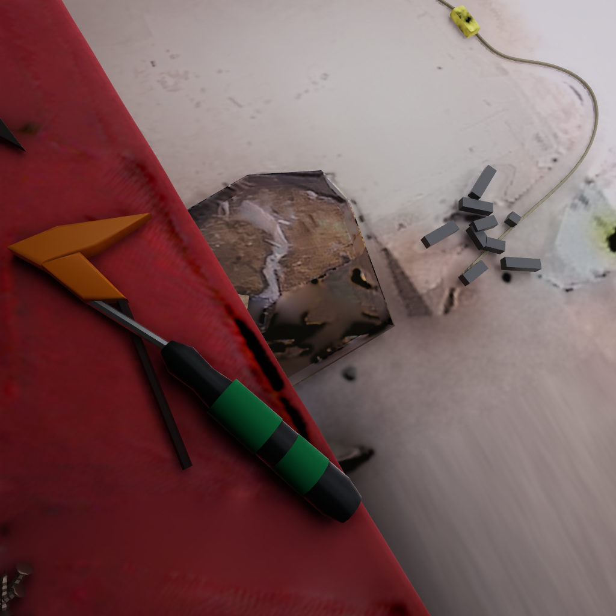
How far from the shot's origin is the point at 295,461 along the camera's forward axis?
0.819ft

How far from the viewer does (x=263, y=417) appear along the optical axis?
25.3 centimetres

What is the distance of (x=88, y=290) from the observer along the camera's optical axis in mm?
265

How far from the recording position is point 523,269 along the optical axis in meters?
1.313

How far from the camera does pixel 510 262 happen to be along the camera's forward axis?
4.246 feet

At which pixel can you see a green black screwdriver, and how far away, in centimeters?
[271, 450], 25.0 centimeters

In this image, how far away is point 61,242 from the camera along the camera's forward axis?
26.6 centimetres

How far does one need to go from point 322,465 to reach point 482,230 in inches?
46.88

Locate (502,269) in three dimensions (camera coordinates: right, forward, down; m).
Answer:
(0.533, 1.310, -0.105)

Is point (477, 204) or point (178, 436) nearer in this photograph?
point (178, 436)

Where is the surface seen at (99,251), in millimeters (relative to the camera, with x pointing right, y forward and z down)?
(-122, 278, -33)

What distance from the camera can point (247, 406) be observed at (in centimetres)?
25.3

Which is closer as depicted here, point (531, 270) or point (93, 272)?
point (93, 272)

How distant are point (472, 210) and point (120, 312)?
1246mm

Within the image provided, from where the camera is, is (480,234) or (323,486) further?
(480,234)

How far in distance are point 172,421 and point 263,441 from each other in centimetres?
5.2

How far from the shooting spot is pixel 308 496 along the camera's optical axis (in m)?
0.252

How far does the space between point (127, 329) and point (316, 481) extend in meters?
0.133
